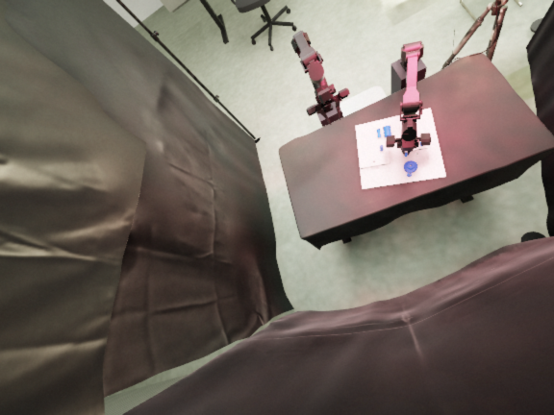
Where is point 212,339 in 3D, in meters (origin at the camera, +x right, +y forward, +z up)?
(-0.277, 1.094, -0.626)

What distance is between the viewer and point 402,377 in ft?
1.43

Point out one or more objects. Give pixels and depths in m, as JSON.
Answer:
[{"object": "light stand", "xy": [468, 35], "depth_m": 0.965}]

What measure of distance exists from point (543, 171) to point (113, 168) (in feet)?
8.06

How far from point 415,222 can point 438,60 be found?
153.1cm

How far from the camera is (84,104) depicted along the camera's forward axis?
1026 mm

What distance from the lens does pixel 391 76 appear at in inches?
47.56

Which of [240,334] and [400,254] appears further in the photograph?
[400,254]

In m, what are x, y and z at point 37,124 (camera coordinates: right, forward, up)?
(-0.748, 0.859, 0.269)

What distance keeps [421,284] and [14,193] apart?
1.97 meters

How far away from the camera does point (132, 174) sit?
1.06m

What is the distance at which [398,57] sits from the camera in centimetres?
192.3

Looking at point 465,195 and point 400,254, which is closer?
point 465,195

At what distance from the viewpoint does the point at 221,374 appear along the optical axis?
0.78 m

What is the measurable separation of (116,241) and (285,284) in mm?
1317

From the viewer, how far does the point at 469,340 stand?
0.45m

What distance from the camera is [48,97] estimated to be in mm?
924

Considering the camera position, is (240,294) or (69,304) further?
(240,294)
